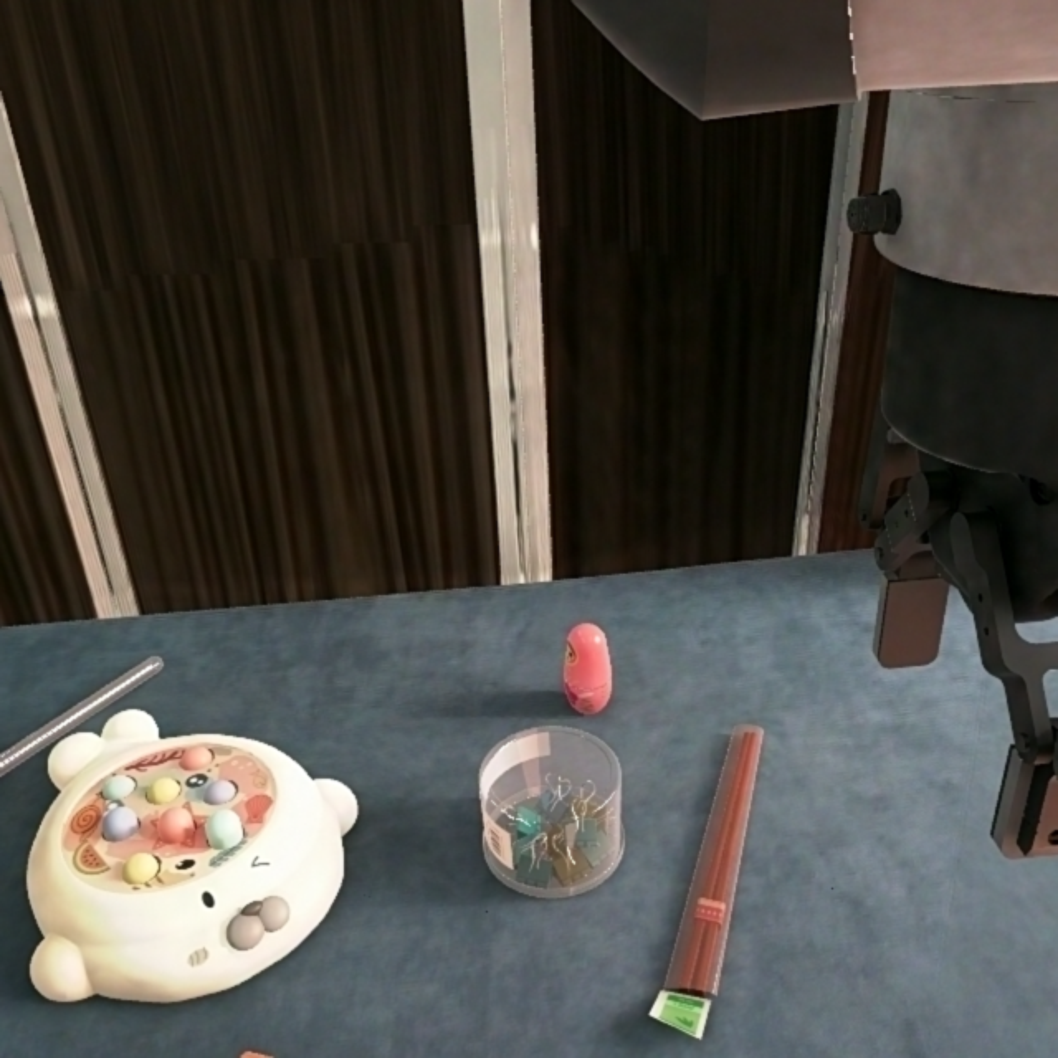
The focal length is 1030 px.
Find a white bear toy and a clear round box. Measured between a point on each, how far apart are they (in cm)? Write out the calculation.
White bear toy: pixel (157, 906), depth ≈ 63.5 cm
Clear round box: pixel (539, 812), depth ≈ 66.1 cm
Offset across the image ≈ 24.2 cm
Depth offset = 66.1 - 63.5 = 2.6 cm
Distance = √(offset across the image² + depth offset²) = √(24.2² + 2.6²) = 24.3 cm
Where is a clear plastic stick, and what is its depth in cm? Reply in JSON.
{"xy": [124, 685], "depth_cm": 89.8}
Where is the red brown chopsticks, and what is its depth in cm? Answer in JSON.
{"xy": [698, 943], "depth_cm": 63.4}
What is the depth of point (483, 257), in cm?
95.3
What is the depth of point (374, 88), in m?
0.906
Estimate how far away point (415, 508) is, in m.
1.088
